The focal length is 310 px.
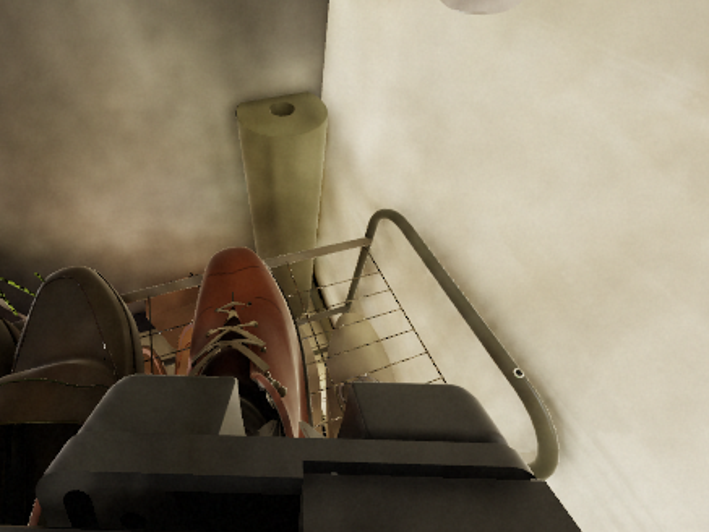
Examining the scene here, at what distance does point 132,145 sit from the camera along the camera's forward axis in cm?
40.2

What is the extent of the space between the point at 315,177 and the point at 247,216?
0.21 m

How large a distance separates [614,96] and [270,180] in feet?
1.30

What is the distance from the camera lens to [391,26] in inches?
12.35

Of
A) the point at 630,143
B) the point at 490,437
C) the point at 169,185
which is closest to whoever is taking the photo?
the point at 490,437

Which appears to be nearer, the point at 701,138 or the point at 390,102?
the point at 701,138

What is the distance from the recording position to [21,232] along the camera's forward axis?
1.340 feet

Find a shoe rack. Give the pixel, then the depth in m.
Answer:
(541, 419), 0.266 m

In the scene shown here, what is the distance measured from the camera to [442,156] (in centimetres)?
30.5

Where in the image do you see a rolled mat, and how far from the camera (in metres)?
(286, 128), 0.421 metres

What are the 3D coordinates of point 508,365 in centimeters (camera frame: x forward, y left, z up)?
(28.0, -10.9, -7.5)

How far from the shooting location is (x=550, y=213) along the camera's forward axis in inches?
9.25

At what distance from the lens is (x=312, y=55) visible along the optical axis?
1.468 ft

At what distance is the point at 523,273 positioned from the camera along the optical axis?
26.7 cm

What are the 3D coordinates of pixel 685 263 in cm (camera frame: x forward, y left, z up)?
(18.7, -14.8, 0.3)

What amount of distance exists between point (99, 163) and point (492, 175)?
522mm

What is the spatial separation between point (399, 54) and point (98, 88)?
377 millimetres

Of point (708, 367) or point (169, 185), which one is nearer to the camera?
point (708, 367)

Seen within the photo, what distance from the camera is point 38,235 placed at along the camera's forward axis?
427 millimetres
